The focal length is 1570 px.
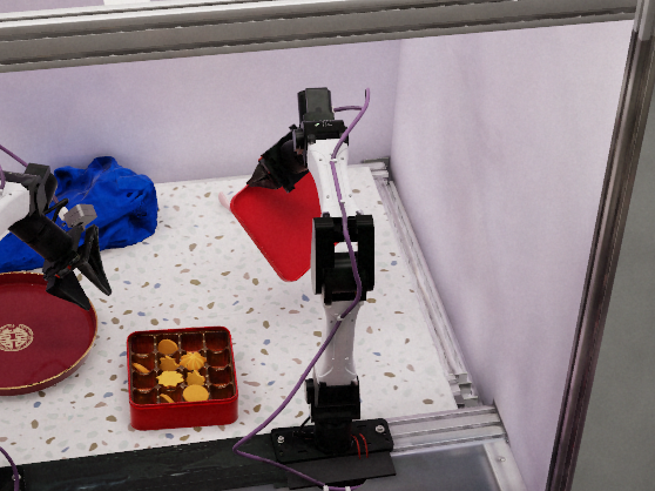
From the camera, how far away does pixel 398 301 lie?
9.617 ft

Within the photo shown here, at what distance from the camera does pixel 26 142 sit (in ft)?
10.080

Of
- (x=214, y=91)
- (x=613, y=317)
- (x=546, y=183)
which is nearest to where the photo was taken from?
(x=546, y=183)

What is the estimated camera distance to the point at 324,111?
257.3 cm

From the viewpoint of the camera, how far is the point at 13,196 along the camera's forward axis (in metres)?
2.479

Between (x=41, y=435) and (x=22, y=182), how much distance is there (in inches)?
17.16

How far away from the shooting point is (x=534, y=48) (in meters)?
2.326

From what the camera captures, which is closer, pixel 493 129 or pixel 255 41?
pixel 255 41

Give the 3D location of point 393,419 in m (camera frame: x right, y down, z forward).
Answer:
(0.114, 0.300, 2.697)

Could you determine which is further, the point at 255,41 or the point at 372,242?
the point at 372,242

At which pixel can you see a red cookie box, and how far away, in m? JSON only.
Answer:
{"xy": [210, 409], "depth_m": 2.646}

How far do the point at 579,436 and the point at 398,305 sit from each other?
672 millimetres

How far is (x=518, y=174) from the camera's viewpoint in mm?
2466

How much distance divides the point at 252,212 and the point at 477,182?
15.48 inches

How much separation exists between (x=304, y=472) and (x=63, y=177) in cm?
86.1

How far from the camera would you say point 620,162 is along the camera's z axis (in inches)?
78.16

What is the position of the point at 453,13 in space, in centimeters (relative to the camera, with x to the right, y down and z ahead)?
(14.7, -26.9, 182.1)

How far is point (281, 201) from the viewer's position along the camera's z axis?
277.1cm
